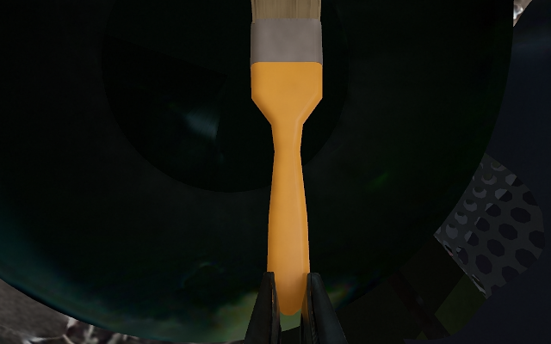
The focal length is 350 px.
**Estimate how far from the lens the small yellow paint brush at (287, 72) is. Measure in centimetres. Just the number.**
13.4

**The small yellow paint brush at (287, 72) and the point at (535, 338): distance in centimetres? Just the number.**
15.3

**How far is the point at (324, 321) from me, looking through this camera in centimetres? Just the number.**
9.7

**I'd like the distance from the camera to the point at (535, 338). Measure in centimetres. Just the number.**
14.9

